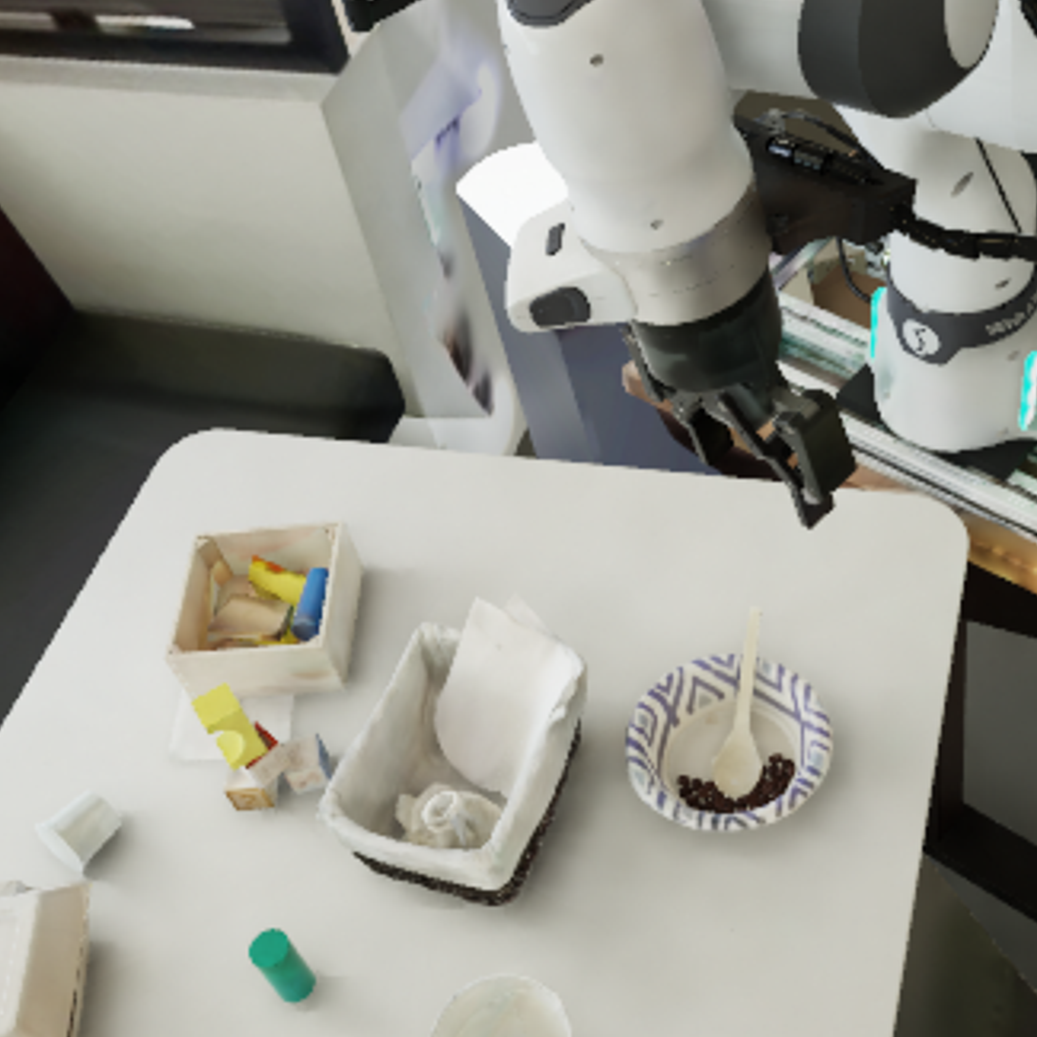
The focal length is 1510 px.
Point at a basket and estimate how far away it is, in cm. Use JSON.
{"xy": [410, 764], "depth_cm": 116.0}
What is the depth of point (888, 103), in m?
0.644
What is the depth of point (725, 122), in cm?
66.4
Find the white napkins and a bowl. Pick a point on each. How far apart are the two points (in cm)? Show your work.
White napkins: pixel (496, 684), depth: about 112.6 cm
Bowl: pixel (668, 741), depth: about 114.9 cm
Difference across the image: about 13.7 cm
Depth difference = 114.9 - 112.6 = 2.3 cm
Straight-line distance = sqrt(difference across the image^2 + depth difference^2) = sqrt(13.7^2 + 2.3^2) = 13.9 cm
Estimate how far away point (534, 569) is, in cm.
128.8
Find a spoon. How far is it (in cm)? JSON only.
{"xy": [738, 757], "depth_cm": 113.1}
